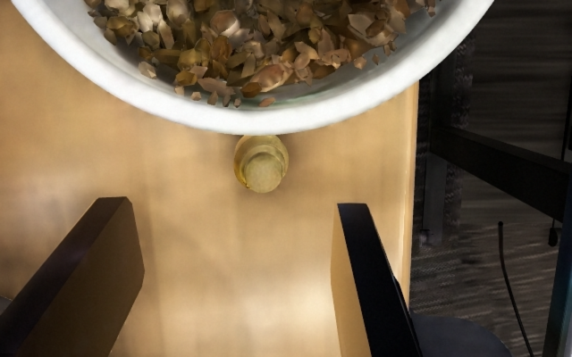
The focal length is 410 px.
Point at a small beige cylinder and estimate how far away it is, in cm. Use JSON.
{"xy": [260, 162], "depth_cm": 9.2}
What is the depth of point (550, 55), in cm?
106.6
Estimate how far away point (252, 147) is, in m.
0.097
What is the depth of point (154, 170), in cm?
12.1
